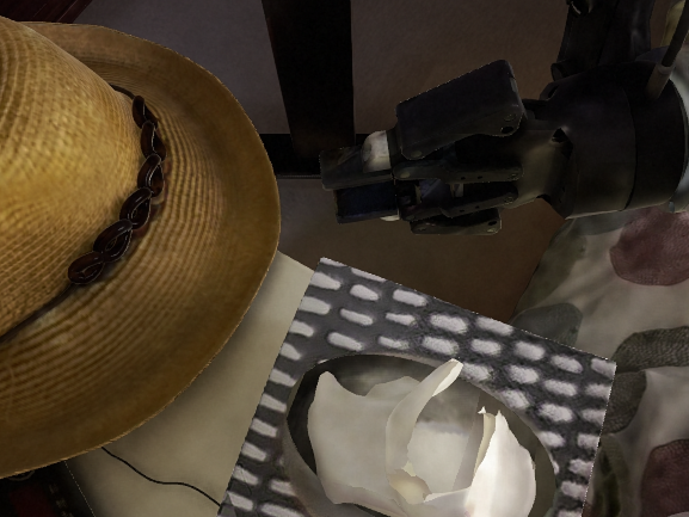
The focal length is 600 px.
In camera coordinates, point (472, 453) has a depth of 215 millimetres.
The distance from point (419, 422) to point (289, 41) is 617 millimetres.
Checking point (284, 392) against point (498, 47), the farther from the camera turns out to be point (498, 47).
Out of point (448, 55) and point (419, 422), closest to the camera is point (419, 422).
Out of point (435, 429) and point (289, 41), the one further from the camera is point (289, 41).
